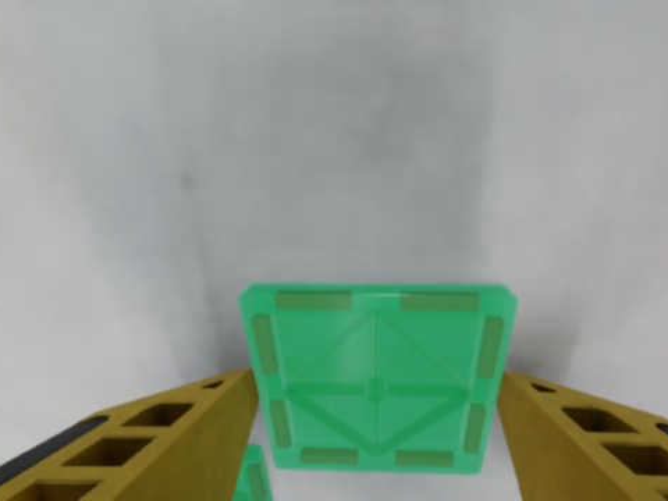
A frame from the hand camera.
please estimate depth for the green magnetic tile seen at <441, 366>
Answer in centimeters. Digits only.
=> 7.7
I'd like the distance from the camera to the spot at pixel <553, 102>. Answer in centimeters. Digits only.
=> 5.6
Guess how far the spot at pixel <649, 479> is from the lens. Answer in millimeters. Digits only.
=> 37
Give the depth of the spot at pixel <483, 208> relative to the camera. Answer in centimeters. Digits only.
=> 6.8
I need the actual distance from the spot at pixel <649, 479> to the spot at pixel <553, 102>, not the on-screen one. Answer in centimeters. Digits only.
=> 7.3
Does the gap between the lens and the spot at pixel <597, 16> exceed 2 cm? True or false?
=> true
